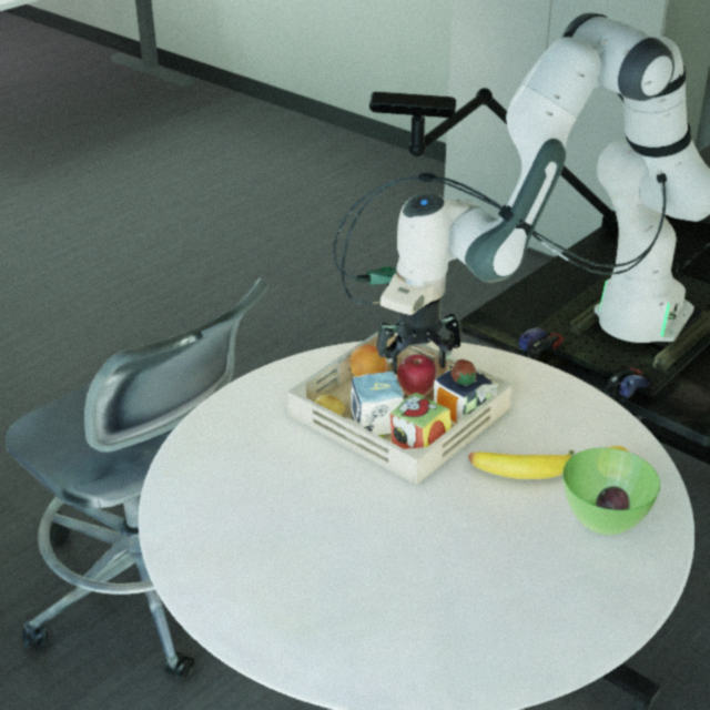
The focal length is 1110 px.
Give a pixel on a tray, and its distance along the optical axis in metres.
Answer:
[428, 457], 1.874 metres

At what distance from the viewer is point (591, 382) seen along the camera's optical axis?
223.4 cm

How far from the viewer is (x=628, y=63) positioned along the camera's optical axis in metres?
1.820

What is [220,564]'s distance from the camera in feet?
5.675

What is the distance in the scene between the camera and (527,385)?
83.18 inches

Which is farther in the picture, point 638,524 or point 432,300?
point 432,300

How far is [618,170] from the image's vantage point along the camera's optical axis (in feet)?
7.028

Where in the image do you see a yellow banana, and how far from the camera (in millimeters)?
(550,465), 1869 millimeters

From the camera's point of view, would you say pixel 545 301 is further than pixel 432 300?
Yes

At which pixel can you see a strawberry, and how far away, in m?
[464, 377], 1.951 m

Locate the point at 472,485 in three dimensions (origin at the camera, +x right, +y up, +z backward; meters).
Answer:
(0.198, -0.221, -1.878)

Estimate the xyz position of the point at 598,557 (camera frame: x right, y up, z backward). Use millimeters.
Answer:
(381, -317, -1737)

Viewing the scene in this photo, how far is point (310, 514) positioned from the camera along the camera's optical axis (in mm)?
1822

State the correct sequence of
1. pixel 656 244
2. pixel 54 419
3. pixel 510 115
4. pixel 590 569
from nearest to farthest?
1. pixel 590 569
2. pixel 510 115
3. pixel 656 244
4. pixel 54 419

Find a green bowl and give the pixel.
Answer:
[588, 464]

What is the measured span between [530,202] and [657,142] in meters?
0.351

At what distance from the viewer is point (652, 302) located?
2239 millimetres

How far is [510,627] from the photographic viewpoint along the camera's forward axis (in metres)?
1.621

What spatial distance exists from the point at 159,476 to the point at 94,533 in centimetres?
130.7

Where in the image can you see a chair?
[141,384]

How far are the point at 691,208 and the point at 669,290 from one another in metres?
0.248

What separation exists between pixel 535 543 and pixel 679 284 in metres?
0.816
